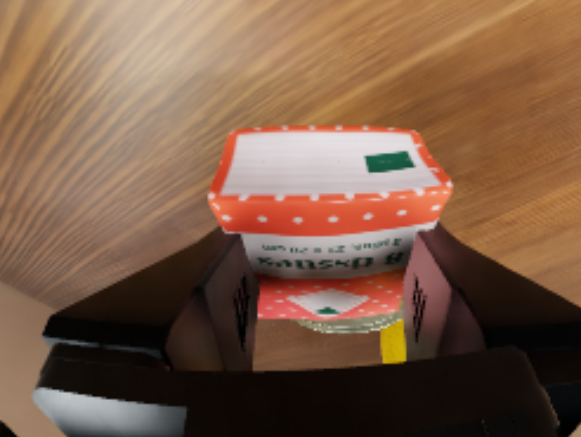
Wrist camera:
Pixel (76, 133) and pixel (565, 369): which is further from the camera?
Pixel (76, 133)
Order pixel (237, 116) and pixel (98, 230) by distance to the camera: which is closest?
Pixel (237, 116)
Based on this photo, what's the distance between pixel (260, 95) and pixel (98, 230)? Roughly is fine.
16 centimetres
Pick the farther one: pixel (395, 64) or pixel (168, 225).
Pixel (168, 225)
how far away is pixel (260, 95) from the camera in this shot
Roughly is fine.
17 centimetres
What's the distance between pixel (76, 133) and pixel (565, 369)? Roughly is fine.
22 centimetres
